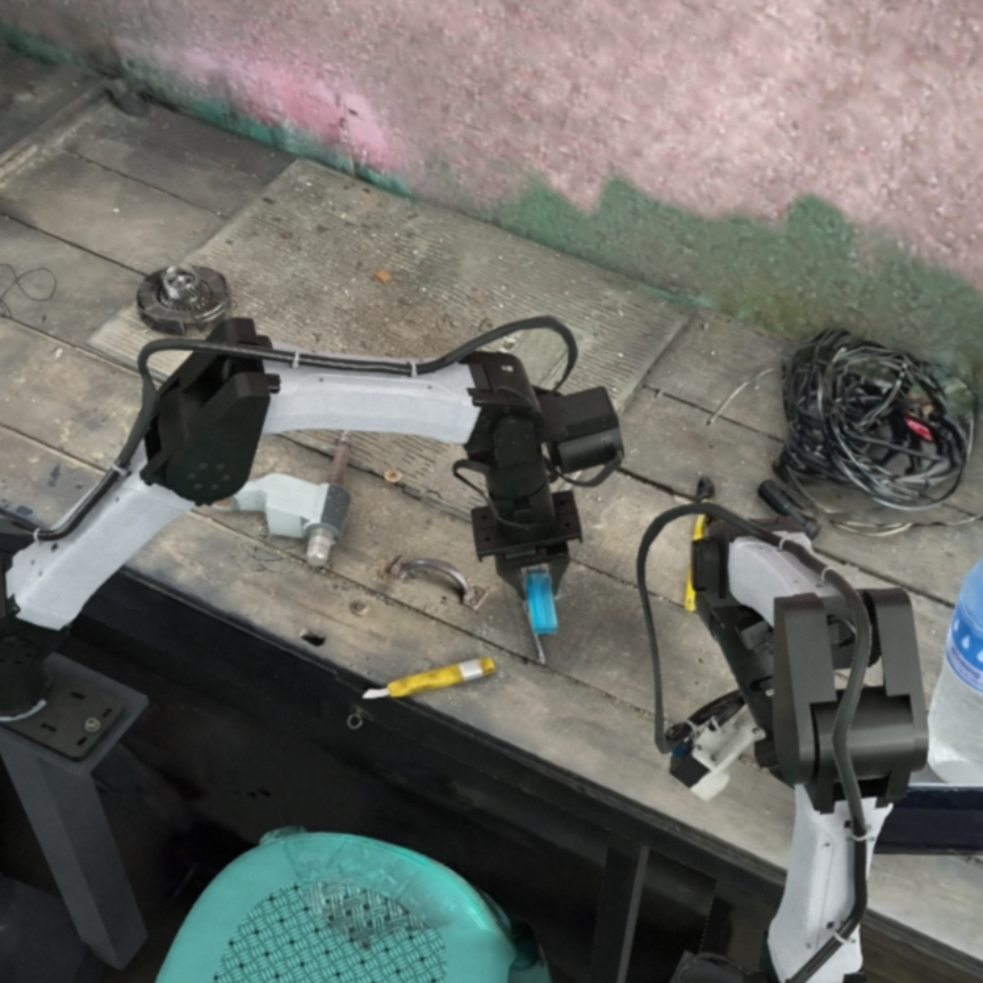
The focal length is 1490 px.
Do you know how wide the dark metal machine component is?
A: 0.17 m B: 0.11 m C: 0.41 m D: 0.26 m
B: 0.11 m
Could you estimate how far the dark metal machine component is from the camera?
A: 0.91 m B: 1.72 m
B: 1.72 m
